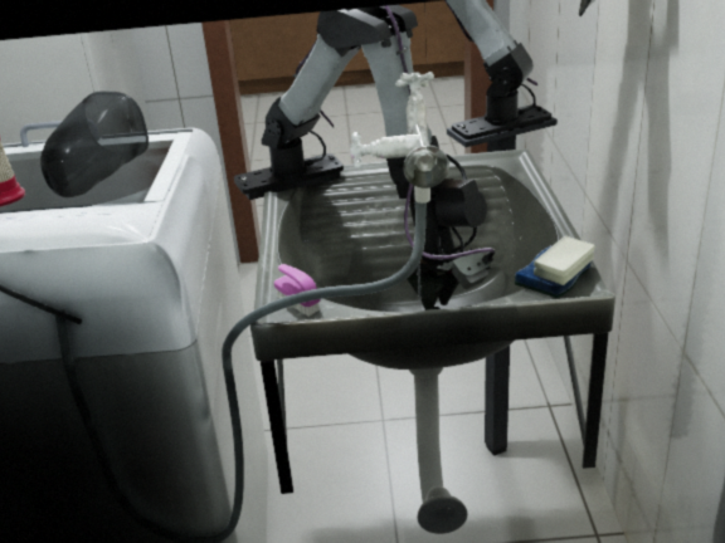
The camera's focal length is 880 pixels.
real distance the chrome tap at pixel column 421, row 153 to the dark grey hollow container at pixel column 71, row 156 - 0.58 m.
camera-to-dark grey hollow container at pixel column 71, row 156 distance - 1.35 m.
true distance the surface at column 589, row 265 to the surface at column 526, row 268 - 0.10 m.
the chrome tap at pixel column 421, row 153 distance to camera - 1.11 m.
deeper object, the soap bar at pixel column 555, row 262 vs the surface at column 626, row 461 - The surface at column 626, row 461.
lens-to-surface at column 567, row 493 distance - 2.11 m.
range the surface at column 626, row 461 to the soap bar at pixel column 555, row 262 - 0.85 m.
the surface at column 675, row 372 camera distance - 1.59 m.
